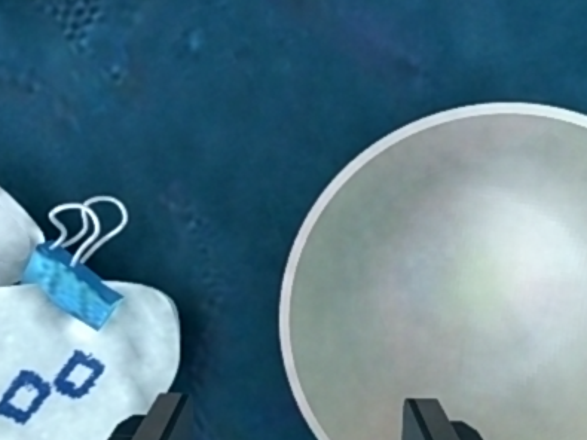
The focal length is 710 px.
The distance between the lens and pixel (20, 357) is 0.23 metres.
Pixel (575, 295) lies at roughly 0.23 metres from the camera.
The blue binder clip at pixel (72, 295) has a depth from the camera of 0.23 metres.
Measured point to point, the blue binder clip at pixel (72, 295) and pixel (575, 295) are 0.16 metres apart.
Relative to the camera, pixel (265, 217) sits at a depth of 0.26 metres.
Seen from the camera, pixel (436, 110) lies at a depth of 0.24 metres.
The estimated depth of pixel (358, 338) from the camera is 0.23 metres.
The actual distance between pixel (20, 357) and pixel (265, 217) is close to 0.09 metres.
